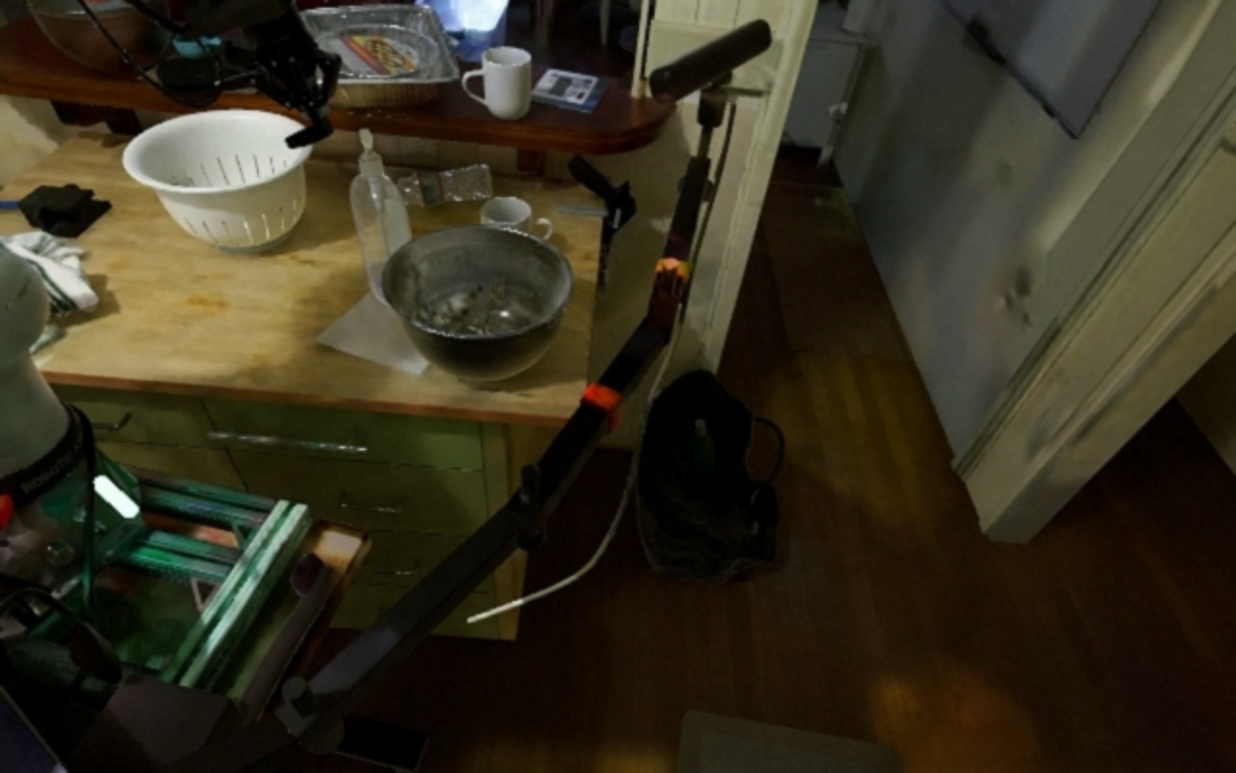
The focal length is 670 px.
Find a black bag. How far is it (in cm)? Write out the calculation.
Pixel: (703, 536)
Endpoints: (705, 583), (712, 373)
Apparent size = √((712 - 705)² + (583 - 373)²) = 210 px
Physical size ≈ 54.1 cm
Depth = focal length × physical size / apparent size = 670 × 54.1 / 210 = 172.6 cm
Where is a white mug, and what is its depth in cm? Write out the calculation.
Pixel: (505, 89)
Endpoints: (462, 83), (531, 83)
Apparent size = 531 - 462 = 69 px
Physical size ≈ 11.7 cm
Depth = focal length × physical size / apparent size = 670 × 11.7 / 69 = 113.6 cm
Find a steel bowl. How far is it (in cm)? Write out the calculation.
Pixel: (518, 343)
Endpoints: (384, 265), (559, 329)
Apparent size = √((559 - 384)² + (329 - 265)²) = 186 px
Physical size ≈ 25.2 cm
Depth = focal length × physical size / apparent size = 670 × 25.2 / 186 = 90.8 cm
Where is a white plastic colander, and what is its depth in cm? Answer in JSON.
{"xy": [255, 203], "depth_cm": 102.7}
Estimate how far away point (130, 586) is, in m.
0.783
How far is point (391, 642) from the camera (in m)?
0.394
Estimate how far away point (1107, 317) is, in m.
1.584
